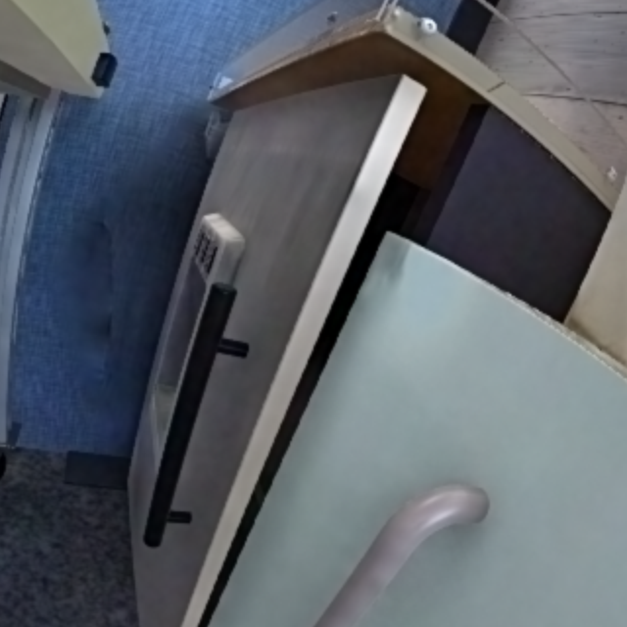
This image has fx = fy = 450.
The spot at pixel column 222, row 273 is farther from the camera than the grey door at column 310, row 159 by 2 inches.
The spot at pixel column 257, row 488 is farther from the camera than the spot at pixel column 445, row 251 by 4 inches.
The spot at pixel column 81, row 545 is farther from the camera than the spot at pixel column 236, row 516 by 9 inches.
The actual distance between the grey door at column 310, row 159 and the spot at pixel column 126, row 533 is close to 20 inches.
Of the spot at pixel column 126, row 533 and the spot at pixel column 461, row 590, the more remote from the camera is the spot at pixel column 126, row 533.
